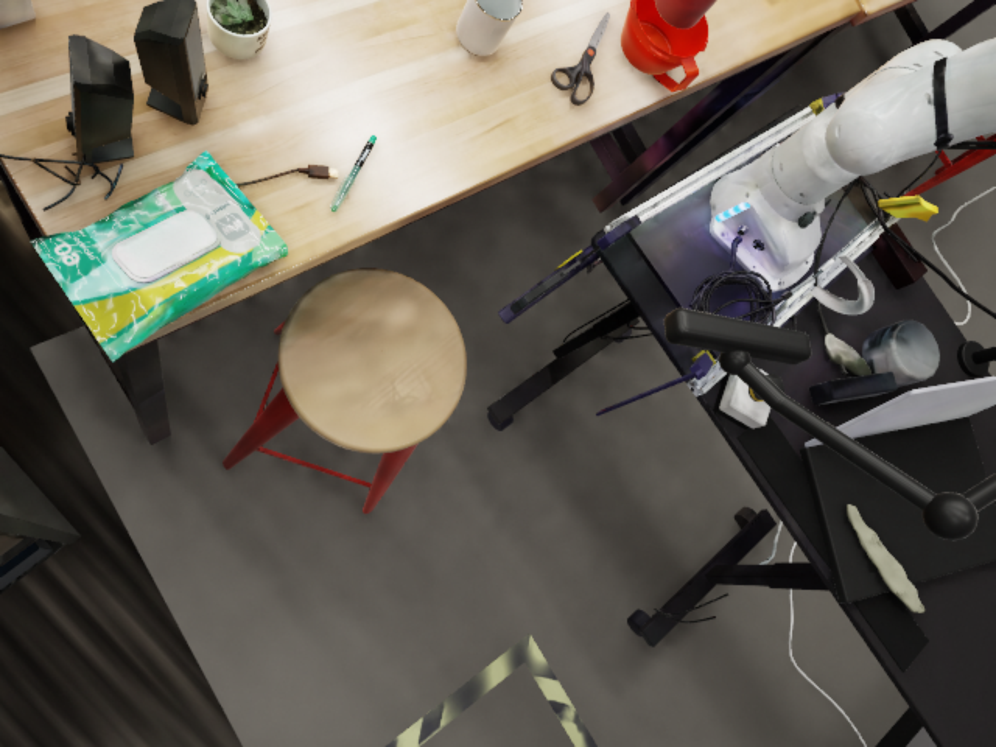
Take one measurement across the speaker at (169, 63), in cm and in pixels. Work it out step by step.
Real size ≈ 7.5 cm
Opposite edges: (141, 67), (205, 59)
Apparent size = √((205 - 141)² + (67 - 59)²) = 64 px
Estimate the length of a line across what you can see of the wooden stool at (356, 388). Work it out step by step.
Real size ≈ 30.3 cm
Opposite edges: (278, 357), (444, 423)
Apparent size = √((444 - 278)² + (423 - 357)²) = 179 px
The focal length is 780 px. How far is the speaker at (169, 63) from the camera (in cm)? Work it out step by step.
Distance = focal length × real size / apparent size = 780 × 7.5 / 64 = 91.4 cm
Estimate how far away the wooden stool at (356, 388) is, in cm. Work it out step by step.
Distance = focal length × real size / apparent size = 780 × 30.3 / 179 = 132.0 cm
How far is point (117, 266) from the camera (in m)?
0.90
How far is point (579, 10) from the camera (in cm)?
128.7
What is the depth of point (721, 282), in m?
1.28
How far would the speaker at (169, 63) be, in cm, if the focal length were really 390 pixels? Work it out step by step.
Distance = focal length × real size / apparent size = 390 × 7.5 / 64 = 45.7 cm
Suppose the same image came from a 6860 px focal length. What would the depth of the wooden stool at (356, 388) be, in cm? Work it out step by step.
Distance = focal length × real size / apparent size = 6860 × 30.3 / 179 = 1161.2 cm
